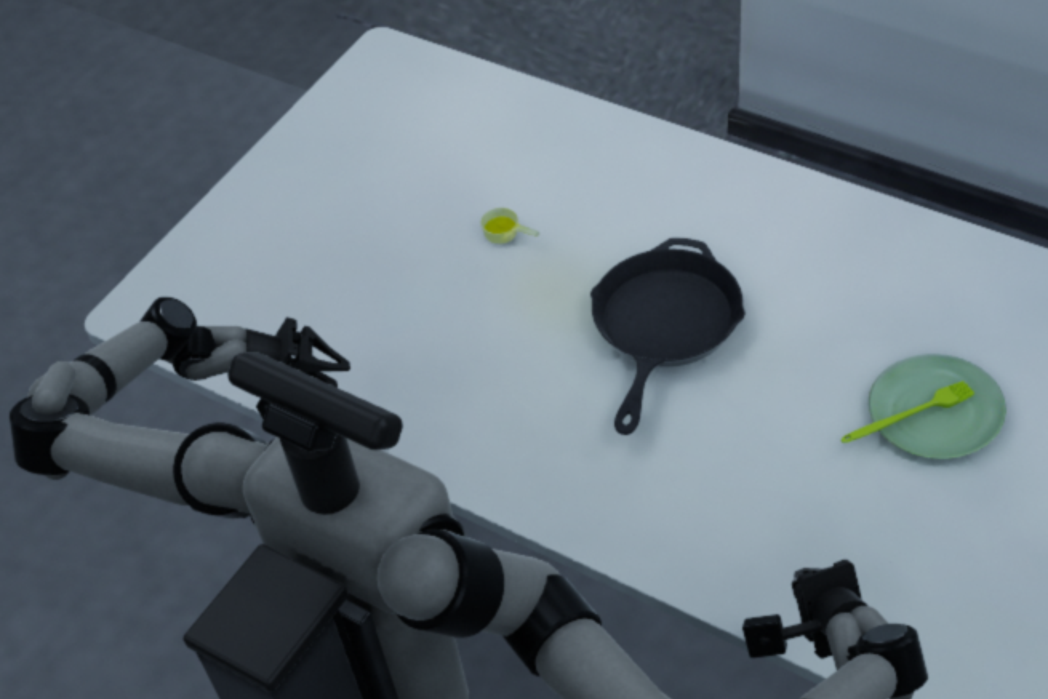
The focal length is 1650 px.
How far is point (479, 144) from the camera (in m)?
2.682
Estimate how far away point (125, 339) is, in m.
2.033
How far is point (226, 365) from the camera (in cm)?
214.3
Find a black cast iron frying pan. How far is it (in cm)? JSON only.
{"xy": [700, 293], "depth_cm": 242.9}
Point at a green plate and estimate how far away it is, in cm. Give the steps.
Pixel: (932, 429)
Opposite edges: (869, 406), (1006, 406)
Apparent span = 1006 - 869 = 137 px
True span ≈ 18.2 cm
Distance from the camera = focal length × true span / apparent span = 1650 × 18.2 / 137 = 219.2 cm
